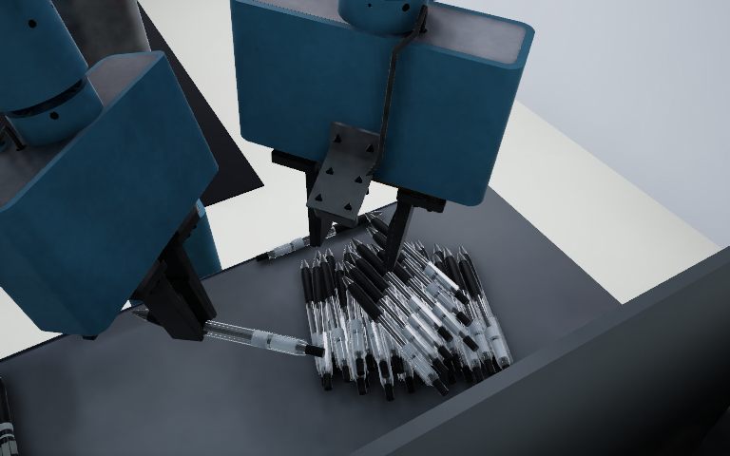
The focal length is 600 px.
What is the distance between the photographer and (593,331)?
0.222 m

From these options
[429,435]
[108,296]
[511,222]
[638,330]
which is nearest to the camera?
[429,435]

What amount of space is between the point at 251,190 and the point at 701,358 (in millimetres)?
1952

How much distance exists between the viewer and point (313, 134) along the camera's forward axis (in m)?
0.320

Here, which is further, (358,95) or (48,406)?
(48,406)

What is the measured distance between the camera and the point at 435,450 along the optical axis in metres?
0.211

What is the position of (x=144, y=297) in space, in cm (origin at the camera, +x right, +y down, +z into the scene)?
(-12.3, 3.9, 33.7)

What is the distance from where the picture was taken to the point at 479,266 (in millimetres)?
583

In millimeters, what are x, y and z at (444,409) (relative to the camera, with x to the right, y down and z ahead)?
(26, 61, 201)

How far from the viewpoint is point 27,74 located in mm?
265

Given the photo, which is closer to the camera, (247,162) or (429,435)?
(429,435)

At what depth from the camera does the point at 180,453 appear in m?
0.456

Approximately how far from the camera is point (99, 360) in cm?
51.7

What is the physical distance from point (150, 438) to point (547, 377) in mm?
353

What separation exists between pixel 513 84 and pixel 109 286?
219 mm

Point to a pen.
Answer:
(280, 342)

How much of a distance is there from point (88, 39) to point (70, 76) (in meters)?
0.406

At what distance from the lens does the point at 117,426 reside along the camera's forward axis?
0.473m
